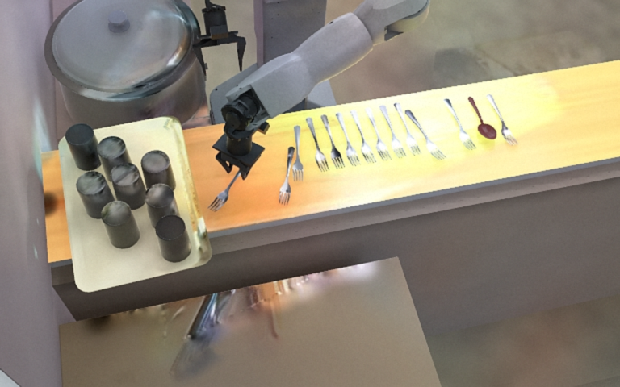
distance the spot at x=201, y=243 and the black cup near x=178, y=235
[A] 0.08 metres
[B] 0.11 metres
B
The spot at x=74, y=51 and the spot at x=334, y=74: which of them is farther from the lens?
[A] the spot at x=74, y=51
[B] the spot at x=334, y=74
A
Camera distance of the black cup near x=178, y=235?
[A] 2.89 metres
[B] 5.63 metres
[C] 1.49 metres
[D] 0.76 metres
C
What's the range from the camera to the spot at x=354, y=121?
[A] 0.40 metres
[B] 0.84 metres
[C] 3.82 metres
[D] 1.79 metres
D
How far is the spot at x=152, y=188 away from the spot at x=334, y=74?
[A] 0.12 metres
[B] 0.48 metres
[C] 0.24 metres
B
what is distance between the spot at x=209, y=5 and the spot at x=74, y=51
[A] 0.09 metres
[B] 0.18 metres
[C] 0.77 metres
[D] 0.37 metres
D
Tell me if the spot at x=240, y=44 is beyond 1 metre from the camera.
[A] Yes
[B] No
A
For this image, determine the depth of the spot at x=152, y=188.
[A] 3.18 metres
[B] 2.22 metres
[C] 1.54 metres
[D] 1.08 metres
C
